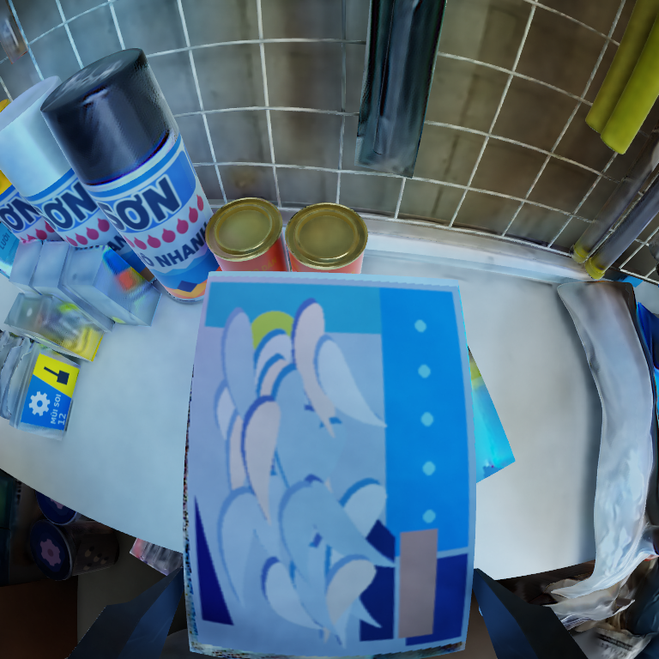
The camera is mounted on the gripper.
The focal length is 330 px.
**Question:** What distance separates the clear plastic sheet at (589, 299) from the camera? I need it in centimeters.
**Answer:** approx. 25.3 cm

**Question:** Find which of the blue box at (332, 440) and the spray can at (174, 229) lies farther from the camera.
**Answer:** the spray can

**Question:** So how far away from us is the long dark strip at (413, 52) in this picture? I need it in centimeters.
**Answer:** approx. 12.1 cm

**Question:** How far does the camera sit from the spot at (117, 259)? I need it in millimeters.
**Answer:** approx. 216 mm

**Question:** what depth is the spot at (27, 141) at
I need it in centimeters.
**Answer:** approx. 10.9 cm

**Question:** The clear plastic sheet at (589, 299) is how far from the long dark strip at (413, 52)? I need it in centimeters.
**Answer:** approx. 27.1 cm

